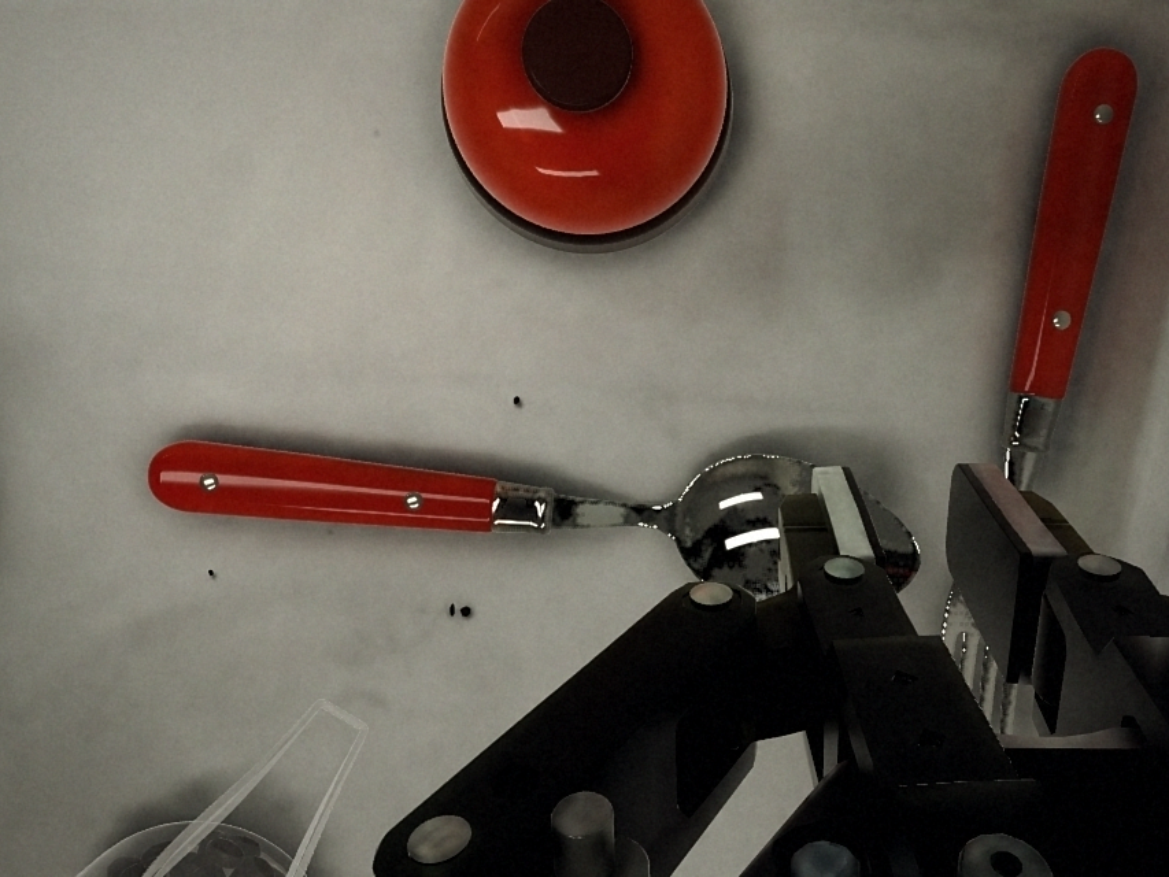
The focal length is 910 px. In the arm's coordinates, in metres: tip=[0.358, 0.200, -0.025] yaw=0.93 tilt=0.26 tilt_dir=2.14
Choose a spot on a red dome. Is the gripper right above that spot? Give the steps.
Red dome: at (544, 80)
Spot straight below the gripper: (813, 460)
Gap right in the image: about -0.063 m
Gap up in the image: about 0.086 m
Image right, in the arm's axes = (cos(yaw), sin(yaw)) = (cos(0.93), sin(0.93)) = (0.598, 0.802)
Image up, in the arm's axes = (-sin(yaw), cos(yaw)) = (-0.802, 0.598)
Move = gap right * image right + gap up * image up = -0.063 * (0.598, 0.802) + 0.086 * (-0.802, 0.598) = (-0.107, 0.001) m
Goal = tip + move = (0.358, 0.200) + (-0.107, 0.001) = (0.251, 0.201) m
Length of the move = sqrt((-0.107)^2 + 0.001^2) = 0.107 m
Lined up (within 0.02 m)? 0.107 >= 0.02, so no
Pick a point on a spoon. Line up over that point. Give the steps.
Spoon: at (716, 529)
Spot straight below the gripper: (813, 460)
Gap right in the image: about -0.026 m
Gap up in the image: about -0.017 m
Image right, in the arm's axes = (cos(yaw), sin(yaw)) = (cos(0.93), sin(0.93)) = (0.598, 0.802)
Image up, in the arm's axes = (-sin(yaw), cos(yaw)) = (-0.802, 0.598)
Move = gap right * image right + gap up * image up = -0.026 * (0.598, 0.802) + (-0.017) * (-0.802, 0.598) = (-0.002, -0.031) m
Goal = tip + move = (0.358, 0.200) + (-0.002, -0.031) = (0.356, 0.169) m
Length of the move = sqrt((-0.002)^2 + (-0.031)^2) = 0.031 m
Lined up already (within 0.02 m)? 0.031 >= 0.02, so no
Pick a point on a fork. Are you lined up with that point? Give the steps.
Fork: at (1098, 73)
Spot straight below the gripper: (813, 460)
Gap right in the image: about 0.068 m
Gap up in the image: about 0.094 m
Image right, in the arm's axes = (cos(yaw), sin(yaw)) = (cos(0.93), sin(0.93)) = (0.598, 0.802)
Image up, in the arm's axes = (-sin(yaw), cos(yaw)) = (-0.802, 0.598)
Move = gap right * image right + gap up * image up = 0.068 * (0.598, 0.802) + 0.094 * (-0.802, 0.598) = (-0.035, 0.111) m
Goal = tip + move = (0.358, 0.200) + (-0.035, 0.111) = (0.323, 0.311) m
Length of the move = sqrt((-0.035)^2 + 0.111^2) = 0.116 m
Lined up (within 0.02 m)? 0.116 >= 0.02, so no
